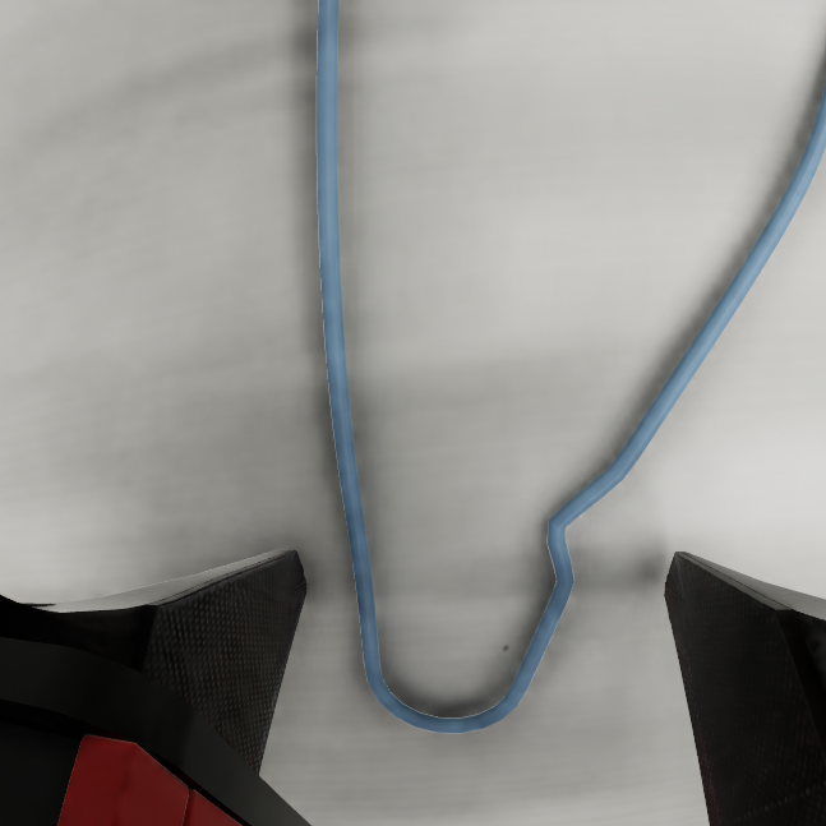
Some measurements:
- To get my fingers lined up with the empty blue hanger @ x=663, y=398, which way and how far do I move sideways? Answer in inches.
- 1.5in to the right
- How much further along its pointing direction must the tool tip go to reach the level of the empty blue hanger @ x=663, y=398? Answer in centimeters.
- 1.6cm
